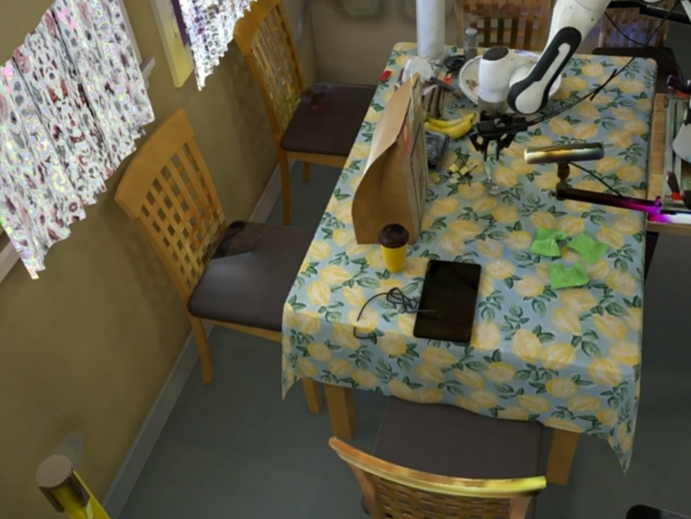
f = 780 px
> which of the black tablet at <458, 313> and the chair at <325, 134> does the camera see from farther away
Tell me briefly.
The chair is the more distant one.
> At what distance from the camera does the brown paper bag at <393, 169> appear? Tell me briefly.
I'd estimate 2.04 m.
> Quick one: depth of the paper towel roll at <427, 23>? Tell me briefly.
The depth is 2.74 m.
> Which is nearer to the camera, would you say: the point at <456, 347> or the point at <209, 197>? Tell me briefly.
Pretty sure it's the point at <456, 347>.
